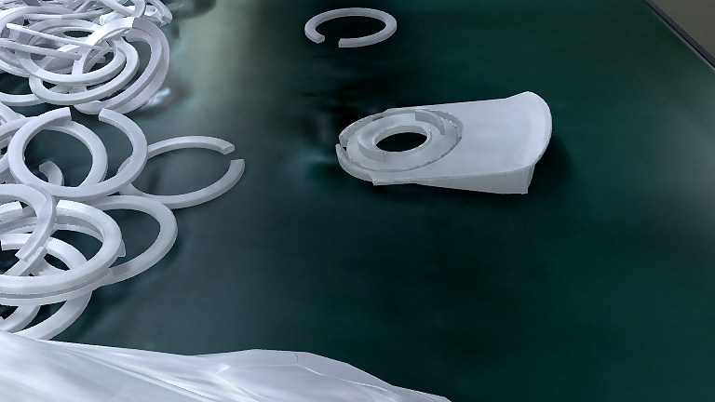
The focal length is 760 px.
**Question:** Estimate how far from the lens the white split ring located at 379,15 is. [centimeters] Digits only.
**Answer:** 43.8

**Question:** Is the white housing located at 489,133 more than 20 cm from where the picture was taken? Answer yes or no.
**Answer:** Yes.

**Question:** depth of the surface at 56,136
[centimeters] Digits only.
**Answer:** 34.4

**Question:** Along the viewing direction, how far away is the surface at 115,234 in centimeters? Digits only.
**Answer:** 25.2

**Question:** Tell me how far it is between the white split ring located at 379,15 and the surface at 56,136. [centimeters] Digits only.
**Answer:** 19.3

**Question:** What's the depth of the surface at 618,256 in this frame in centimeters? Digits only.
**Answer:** 25.5

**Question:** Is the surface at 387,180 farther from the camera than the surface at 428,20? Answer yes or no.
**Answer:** No.

